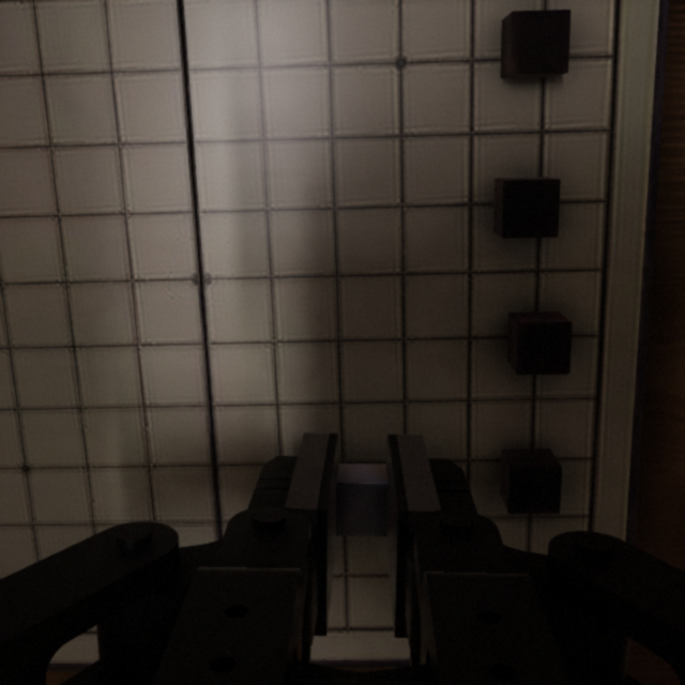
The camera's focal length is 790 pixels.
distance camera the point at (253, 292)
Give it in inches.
6.6 in.
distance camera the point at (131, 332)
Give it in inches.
6.7 in.
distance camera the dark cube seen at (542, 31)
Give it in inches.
5.7 in.
